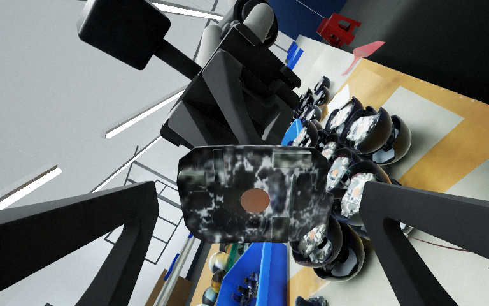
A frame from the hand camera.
How far left or right should I steer the arm to line up with the spot at pixel (381, 296)?
Answer:
I'd say 157 millimeters right.
Is the spot at pixel (209, 26) within 50 millimeters of the gripper's line of approach? Yes or no?
Answer:
no
Sideways, where's the spot at pixel (334, 131) compared to the fingertips?
Answer:
185 millimeters right, more or less.
